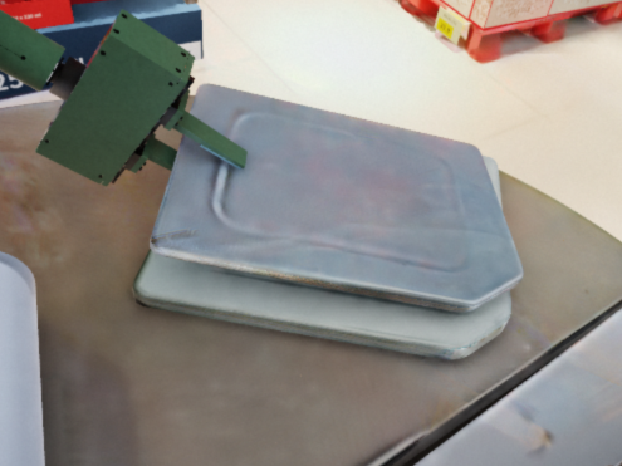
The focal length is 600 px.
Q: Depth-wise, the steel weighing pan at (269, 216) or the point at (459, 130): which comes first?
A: the steel weighing pan at (269, 216)
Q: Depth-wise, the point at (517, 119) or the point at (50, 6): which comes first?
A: the point at (50, 6)
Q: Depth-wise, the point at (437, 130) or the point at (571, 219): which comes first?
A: the point at (571, 219)
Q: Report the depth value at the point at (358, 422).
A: 51cm
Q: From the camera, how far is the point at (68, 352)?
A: 53cm
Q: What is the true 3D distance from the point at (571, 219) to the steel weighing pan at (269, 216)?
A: 38cm
